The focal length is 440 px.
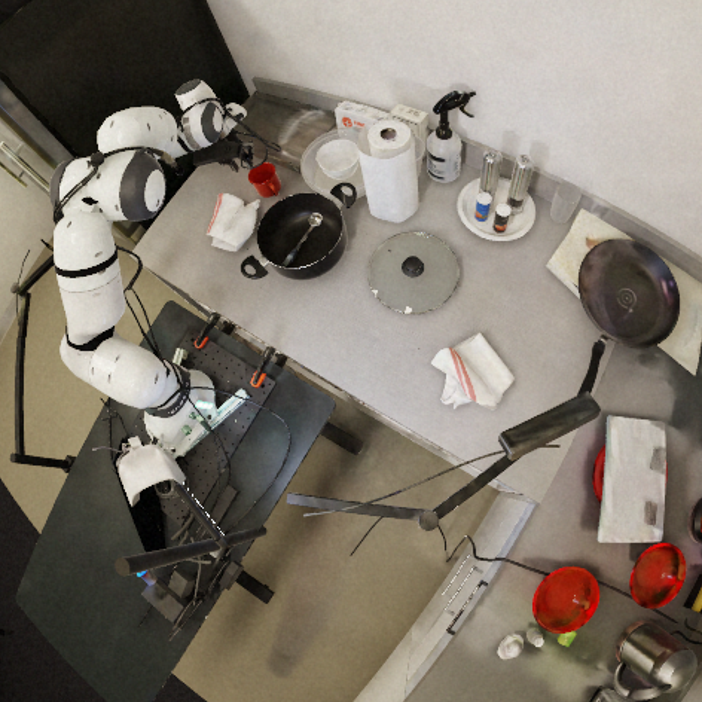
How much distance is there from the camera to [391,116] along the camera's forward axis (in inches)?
45.32

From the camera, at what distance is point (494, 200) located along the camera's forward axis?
1.162 metres

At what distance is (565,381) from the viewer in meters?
1.017

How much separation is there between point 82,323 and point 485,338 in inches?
35.60

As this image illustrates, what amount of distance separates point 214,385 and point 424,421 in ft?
1.783

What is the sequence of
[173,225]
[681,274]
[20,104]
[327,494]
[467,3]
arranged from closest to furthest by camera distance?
[467,3] < [20,104] < [681,274] < [173,225] < [327,494]

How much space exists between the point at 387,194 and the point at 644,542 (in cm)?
110.1

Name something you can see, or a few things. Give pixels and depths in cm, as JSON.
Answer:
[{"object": "frying pan", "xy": [609, 283], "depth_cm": 105.8}, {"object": "kettle", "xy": [661, 662], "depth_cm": 59.7}, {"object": "black pot", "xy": [311, 255], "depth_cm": 123.3}, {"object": "red bowl", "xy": [577, 589], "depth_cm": 85.8}]

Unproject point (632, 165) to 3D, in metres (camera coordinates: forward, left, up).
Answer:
(0.864, -0.693, 0.455)

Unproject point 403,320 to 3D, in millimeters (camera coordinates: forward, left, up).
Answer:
(1134, -137, 79)

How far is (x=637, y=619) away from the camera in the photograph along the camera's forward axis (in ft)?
2.640

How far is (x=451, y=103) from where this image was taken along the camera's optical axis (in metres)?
0.974

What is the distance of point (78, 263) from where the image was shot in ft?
1.866

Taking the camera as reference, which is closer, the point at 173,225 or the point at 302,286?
the point at 302,286

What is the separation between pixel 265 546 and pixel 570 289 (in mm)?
1681

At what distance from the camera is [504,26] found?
28.98 inches

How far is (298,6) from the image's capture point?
3.191 ft

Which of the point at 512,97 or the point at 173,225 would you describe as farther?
the point at 173,225
